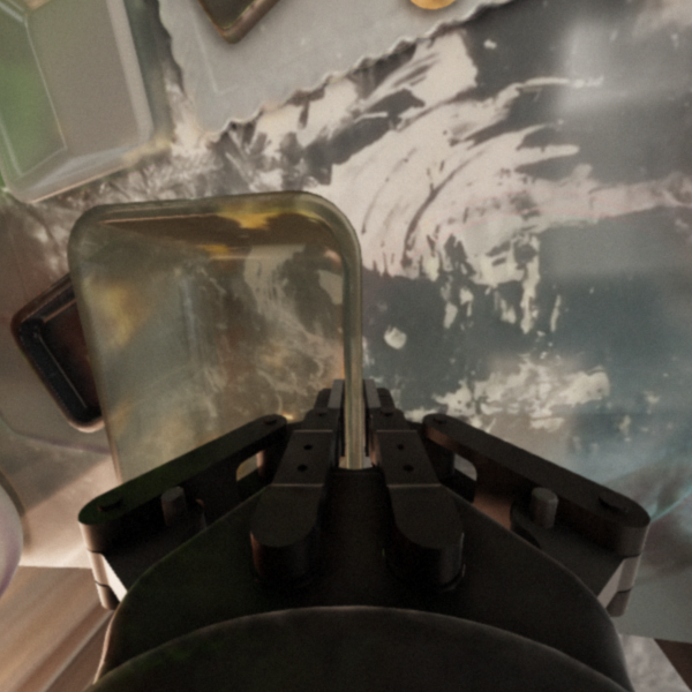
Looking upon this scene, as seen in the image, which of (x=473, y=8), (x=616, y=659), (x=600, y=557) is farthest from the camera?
(x=473, y=8)

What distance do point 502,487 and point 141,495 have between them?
0.09 meters

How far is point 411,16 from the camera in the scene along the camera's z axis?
7.92 inches

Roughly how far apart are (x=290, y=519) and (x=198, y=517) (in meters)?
0.04

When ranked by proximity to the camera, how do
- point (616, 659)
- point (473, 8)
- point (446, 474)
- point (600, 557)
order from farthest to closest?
point (473, 8), point (446, 474), point (600, 557), point (616, 659)

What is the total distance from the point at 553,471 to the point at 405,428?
41 millimetres

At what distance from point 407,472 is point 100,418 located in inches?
13.52

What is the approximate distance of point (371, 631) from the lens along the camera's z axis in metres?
0.02

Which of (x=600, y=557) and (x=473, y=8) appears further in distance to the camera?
(x=473, y=8)

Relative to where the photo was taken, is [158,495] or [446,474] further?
[446,474]

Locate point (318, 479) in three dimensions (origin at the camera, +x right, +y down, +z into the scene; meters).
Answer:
(-0.006, 0.031, 0.069)

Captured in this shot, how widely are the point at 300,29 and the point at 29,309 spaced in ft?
1.10

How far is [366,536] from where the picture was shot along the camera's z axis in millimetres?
61

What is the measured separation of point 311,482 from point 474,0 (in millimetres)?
295

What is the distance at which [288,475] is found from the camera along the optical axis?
71 mm

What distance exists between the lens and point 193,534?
72mm

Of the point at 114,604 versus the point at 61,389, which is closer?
the point at 114,604

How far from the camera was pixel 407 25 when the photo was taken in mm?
202

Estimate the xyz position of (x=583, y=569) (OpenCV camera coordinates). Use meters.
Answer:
(0.048, 0.045, 0.061)

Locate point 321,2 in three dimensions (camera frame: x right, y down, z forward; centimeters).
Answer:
(-1.7, -23.5, 20.8)

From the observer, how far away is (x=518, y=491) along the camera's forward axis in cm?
7.9

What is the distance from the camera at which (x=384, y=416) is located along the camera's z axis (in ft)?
0.36

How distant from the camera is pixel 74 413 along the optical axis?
11.98 inches
